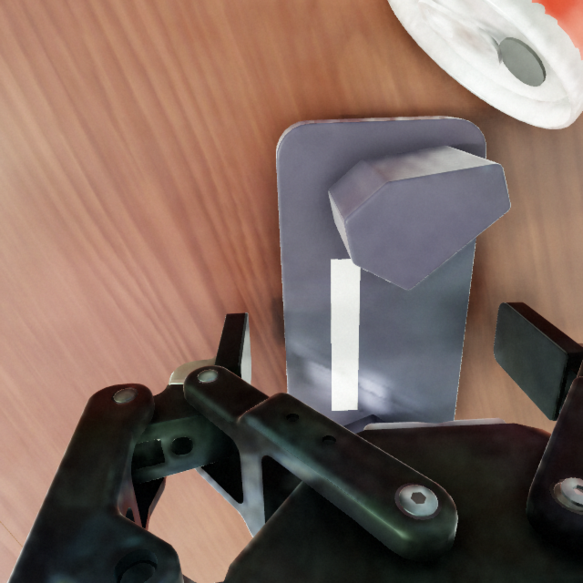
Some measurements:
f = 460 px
In the actual world, pixel <240, 428> is how far from pixel <475, 12>? Round it. 10 cm
In three-dimensional space, how far apart are pixel <436, 280> and pixel <297, 505>? Round it. 9 cm
What's nearer the camera in this picture, pixel <112, 569> or pixel <475, 12>? pixel <112, 569>
Please give distance of pixel <162, 414> from pixel <112, 569>. Round it. 4 cm
Estimate depth: pixel <487, 59>. Round it. 11 cm
For this image, is the camera closer to pixel <436, 280> or not, when compared with pixel <162, 414>? Answer yes or no. no
Say whether pixel <297, 505> is located less than 3 cm from the camera that shot this. Answer yes or no. no
